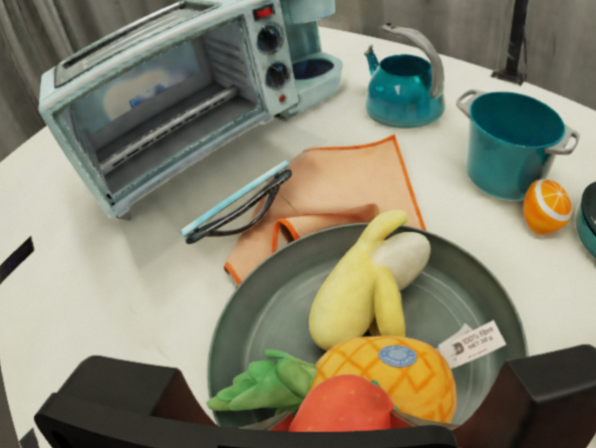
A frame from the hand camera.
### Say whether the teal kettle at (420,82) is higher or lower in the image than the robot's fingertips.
In the image, the teal kettle at (420,82) appears higher than the robot's fingertips.

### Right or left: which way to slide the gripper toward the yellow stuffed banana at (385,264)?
Confirmed: right.

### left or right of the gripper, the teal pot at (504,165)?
Going by the photo, right.

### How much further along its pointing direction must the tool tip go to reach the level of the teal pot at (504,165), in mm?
230 mm in the pointing direction.

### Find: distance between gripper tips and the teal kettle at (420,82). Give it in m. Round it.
Approximately 0.43 m.

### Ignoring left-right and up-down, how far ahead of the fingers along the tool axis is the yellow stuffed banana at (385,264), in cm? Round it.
14 cm in the pointing direction.

